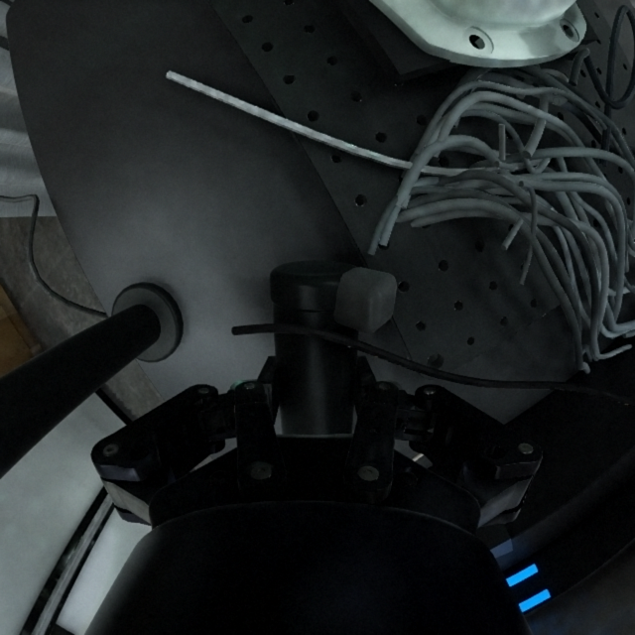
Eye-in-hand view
1. What's the camera's distance to the spot at pixel <268, 308>? [millimeters] Digits only.
183
2. From the camera, how far is the spot at pixel <10, 398>? [millimeters] Digits only.
64
3. Please tell me the depth of the spot at pixel <557, 176> as seen from the camera. [millimeters] Digits only.
126
4. Determine the distance from the spot at pixel <365, 52> to the spot at pixel <611, 475>. [millimeters] Digits only.
295
